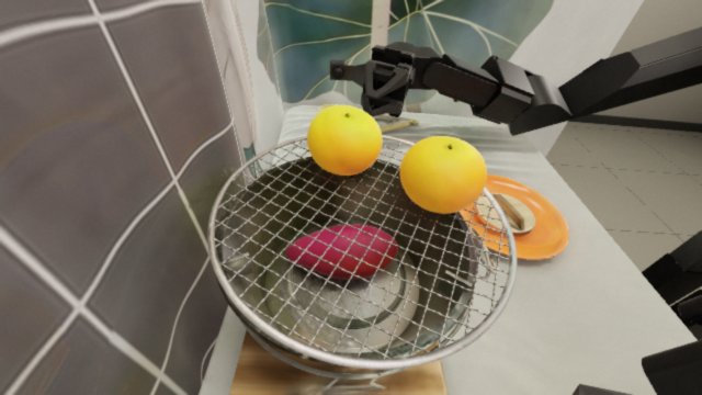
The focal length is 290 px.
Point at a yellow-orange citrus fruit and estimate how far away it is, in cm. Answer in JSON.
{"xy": [333, 150], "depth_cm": 26.5}
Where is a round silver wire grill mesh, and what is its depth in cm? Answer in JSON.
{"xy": [493, 317], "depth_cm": 19.6}
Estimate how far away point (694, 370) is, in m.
0.069
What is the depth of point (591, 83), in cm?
58.4
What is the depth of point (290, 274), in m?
0.313
